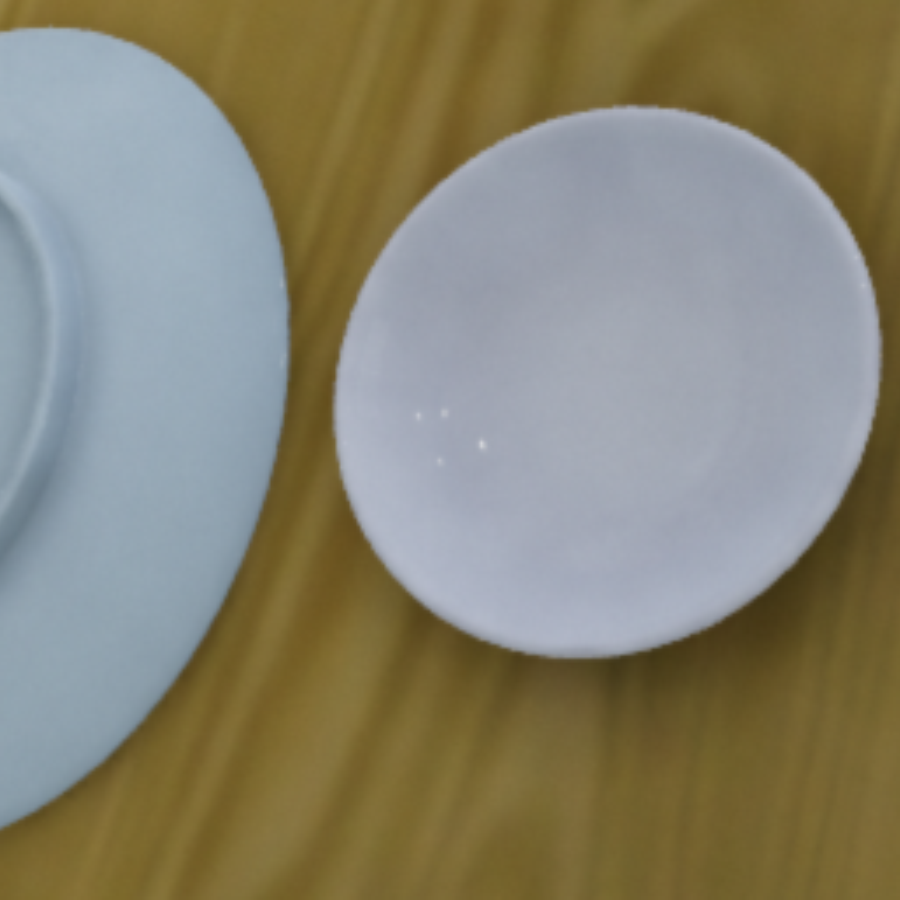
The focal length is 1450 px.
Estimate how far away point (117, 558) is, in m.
0.302
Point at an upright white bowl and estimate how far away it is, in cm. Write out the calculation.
Location: (628, 450)
Edges: (403, 587), (812, 178)
Size in the image = √((812 - 403)² + (587 - 178)²) = 578 px
True size ≈ 9.4 cm
Depth = focal length · true size / size in the image = 1450 · 9.4 / 578 = 23.6 cm
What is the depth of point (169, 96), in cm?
34.0
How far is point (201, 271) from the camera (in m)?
0.315
